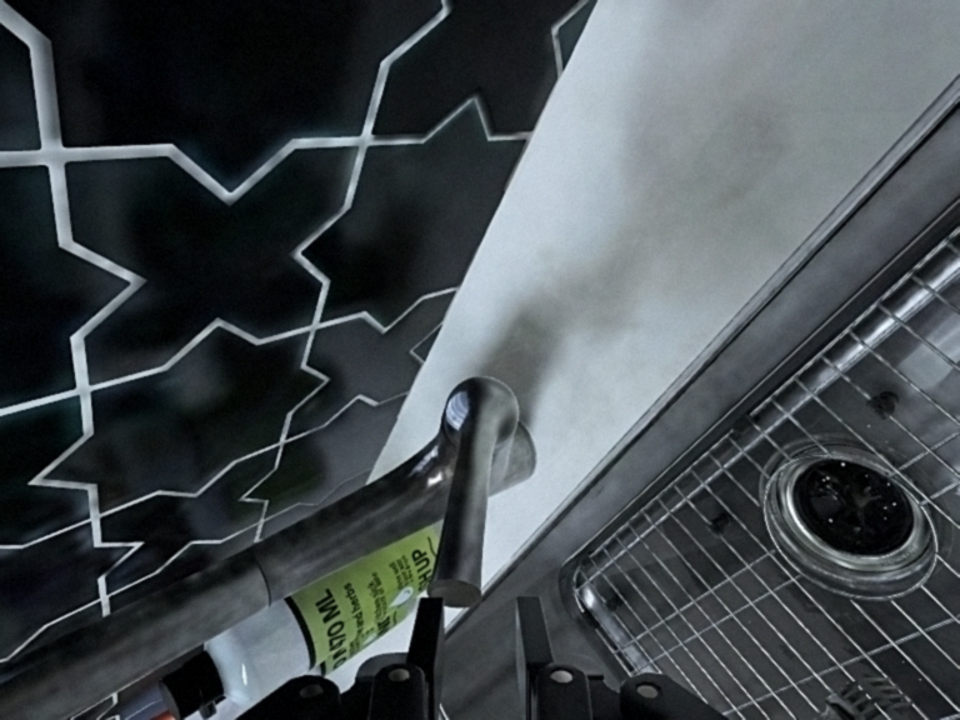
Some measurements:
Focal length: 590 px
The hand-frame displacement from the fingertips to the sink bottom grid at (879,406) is 28.6 centimetres right, 3.0 centimetres up and 24.9 centimetres forward.
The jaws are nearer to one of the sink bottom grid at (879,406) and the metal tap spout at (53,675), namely the metal tap spout.
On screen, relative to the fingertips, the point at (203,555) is higher.
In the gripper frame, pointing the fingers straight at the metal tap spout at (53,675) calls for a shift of 15.5 centimetres left and 3.5 centimetres down.
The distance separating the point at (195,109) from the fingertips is 18.2 centimetres.
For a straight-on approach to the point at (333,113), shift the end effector 5.4 centimetres left and 16.9 centimetres up.
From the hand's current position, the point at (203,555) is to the left.
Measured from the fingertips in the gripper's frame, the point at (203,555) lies 19.9 centimetres left, 7.7 centimetres down and 24.2 centimetres forward.
